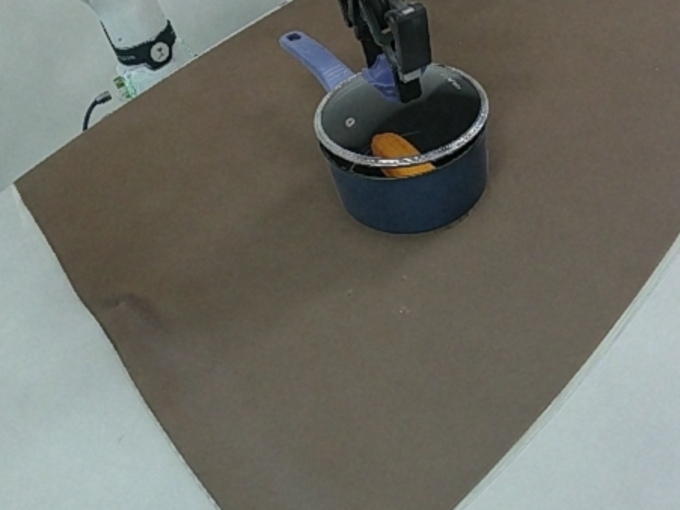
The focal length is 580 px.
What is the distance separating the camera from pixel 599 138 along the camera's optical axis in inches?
23.68

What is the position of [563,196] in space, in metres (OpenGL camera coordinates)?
(0.227, 0.055, -0.560)

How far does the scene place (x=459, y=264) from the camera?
1.761 ft

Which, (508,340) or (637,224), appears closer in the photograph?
(508,340)

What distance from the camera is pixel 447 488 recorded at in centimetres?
40.6

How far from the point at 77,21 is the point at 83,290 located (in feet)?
3.243

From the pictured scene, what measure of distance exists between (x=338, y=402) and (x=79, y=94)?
1276 millimetres

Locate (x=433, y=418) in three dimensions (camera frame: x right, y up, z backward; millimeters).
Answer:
(75, -130, -446)

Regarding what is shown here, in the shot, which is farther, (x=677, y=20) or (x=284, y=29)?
(x=284, y=29)

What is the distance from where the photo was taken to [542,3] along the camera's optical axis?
815mm

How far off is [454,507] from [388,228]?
0.276 meters

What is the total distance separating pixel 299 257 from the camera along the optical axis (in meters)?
0.589

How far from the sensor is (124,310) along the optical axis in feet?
1.946

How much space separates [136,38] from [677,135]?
2.843ft

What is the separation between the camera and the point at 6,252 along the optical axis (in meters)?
0.714

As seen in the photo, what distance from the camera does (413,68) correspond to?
451 millimetres
